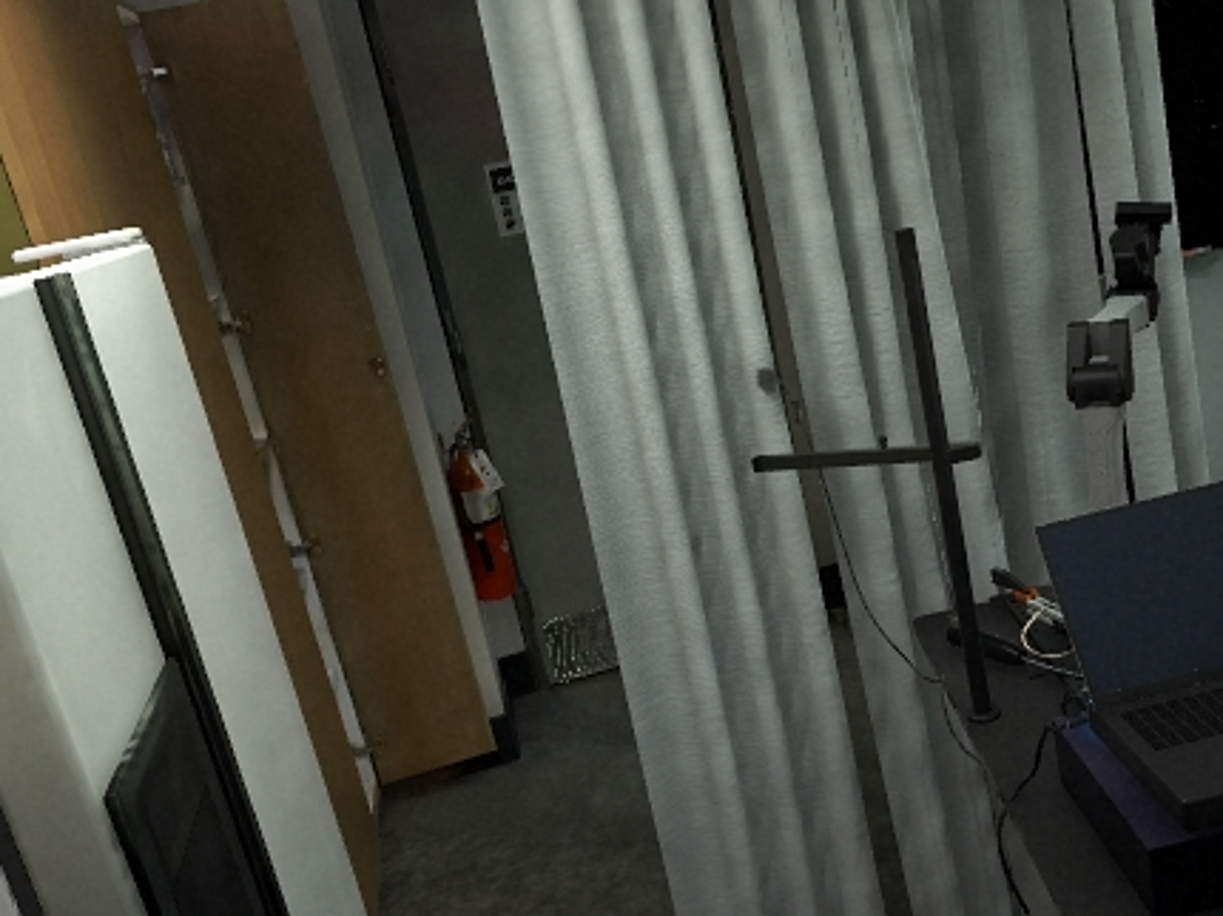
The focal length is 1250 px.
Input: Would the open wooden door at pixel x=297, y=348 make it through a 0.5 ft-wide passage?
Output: Nope
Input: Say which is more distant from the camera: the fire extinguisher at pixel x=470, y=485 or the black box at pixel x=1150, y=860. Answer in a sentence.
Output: Of the fire extinguisher at pixel x=470, y=485 and the black box at pixel x=1150, y=860, the one with the larger depth is the fire extinguisher.
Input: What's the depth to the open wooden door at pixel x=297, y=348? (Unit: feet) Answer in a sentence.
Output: The z-distance from the camera to the open wooden door at pixel x=297, y=348 is 10.1 ft.
